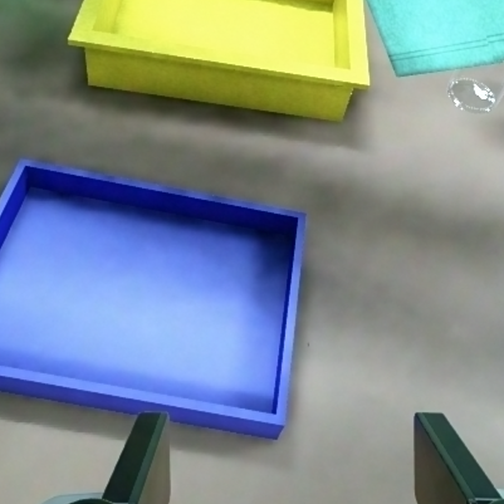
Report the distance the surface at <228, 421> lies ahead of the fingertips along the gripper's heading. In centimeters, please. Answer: approx. 35.2 cm
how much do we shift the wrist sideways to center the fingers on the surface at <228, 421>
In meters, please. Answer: left: 0.037 m
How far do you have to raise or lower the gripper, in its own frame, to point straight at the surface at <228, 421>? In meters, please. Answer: down: 0.155 m
